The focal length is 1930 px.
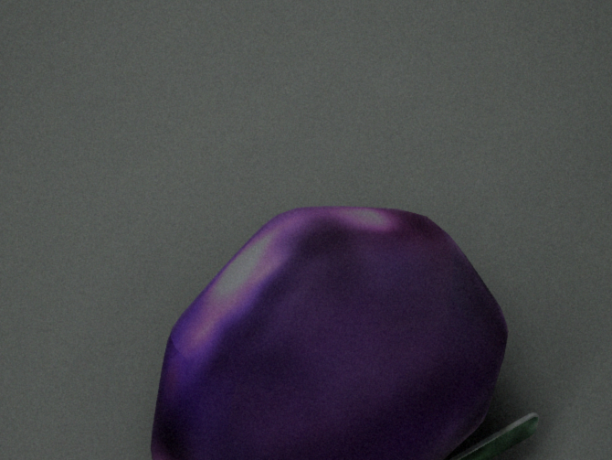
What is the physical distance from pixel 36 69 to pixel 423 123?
4.50 inches

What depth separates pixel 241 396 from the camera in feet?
1.331

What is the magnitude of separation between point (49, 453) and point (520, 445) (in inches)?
4.41

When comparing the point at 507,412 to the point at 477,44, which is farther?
the point at 477,44

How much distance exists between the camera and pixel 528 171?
1.672ft

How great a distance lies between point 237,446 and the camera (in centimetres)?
41.0

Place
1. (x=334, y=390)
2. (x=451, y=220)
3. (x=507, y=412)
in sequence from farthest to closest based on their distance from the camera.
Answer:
(x=451, y=220) → (x=507, y=412) → (x=334, y=390)

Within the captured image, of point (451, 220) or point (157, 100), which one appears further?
point (157, 100)

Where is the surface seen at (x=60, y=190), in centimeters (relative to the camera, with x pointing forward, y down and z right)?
(52.1, -1.1, -6.6)

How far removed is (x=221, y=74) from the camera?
546 mm

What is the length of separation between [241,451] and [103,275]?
10.3cm

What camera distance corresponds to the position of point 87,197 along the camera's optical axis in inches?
20.39

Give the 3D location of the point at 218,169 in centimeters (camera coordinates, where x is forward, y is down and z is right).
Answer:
(52.1, -1.6, -2.4)

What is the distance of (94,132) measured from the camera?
53.5cm

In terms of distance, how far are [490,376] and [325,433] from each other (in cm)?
4.4

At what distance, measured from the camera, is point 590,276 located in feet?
1.586

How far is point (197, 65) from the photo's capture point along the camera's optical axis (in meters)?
0.549

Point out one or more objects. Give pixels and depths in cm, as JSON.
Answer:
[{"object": "purple toy", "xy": [416, 341], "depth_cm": 41.2}]
